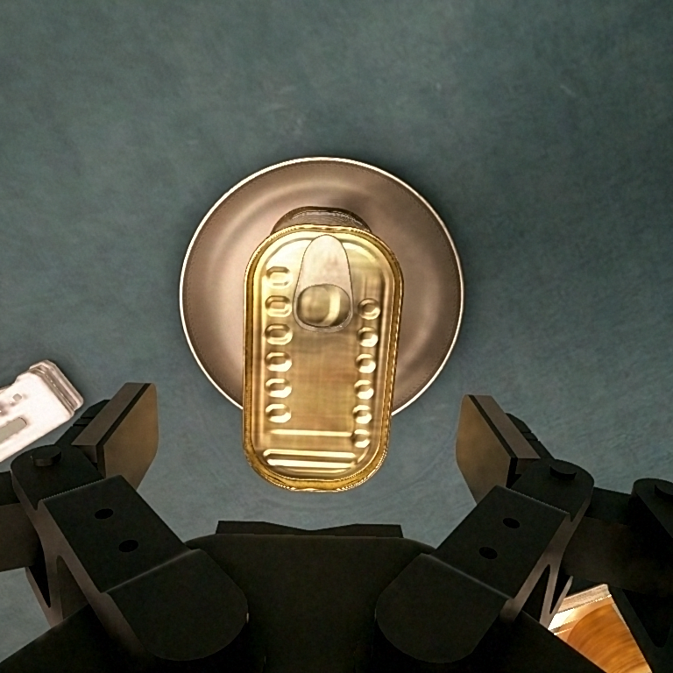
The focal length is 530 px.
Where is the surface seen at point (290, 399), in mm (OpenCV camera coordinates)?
(-17, 23, 191)

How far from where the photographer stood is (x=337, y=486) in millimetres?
199

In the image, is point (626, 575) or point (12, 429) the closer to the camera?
point (626, 575)

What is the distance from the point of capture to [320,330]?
0.181 meters

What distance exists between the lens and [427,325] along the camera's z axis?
27.5 centimetres

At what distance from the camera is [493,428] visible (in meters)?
0.126

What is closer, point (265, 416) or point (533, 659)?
point (533, 659)

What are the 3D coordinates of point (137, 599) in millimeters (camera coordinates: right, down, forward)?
(-23, 30, 60)

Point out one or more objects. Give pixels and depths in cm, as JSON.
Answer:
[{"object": "can", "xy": [335, 331], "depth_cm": 18.2}, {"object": "white folding laptop stand", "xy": [36, 406], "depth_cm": 26.7}]

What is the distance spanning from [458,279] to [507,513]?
18.5 centimetres

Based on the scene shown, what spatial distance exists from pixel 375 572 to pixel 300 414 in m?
0.117

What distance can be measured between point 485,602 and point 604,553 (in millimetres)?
53

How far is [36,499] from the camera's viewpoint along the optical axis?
0.290 feet

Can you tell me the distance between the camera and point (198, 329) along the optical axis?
0.869ft

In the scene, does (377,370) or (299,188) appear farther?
(299,188)

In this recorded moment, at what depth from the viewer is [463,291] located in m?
0.259

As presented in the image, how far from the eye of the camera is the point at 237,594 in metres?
0.062

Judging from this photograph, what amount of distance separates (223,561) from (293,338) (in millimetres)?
110
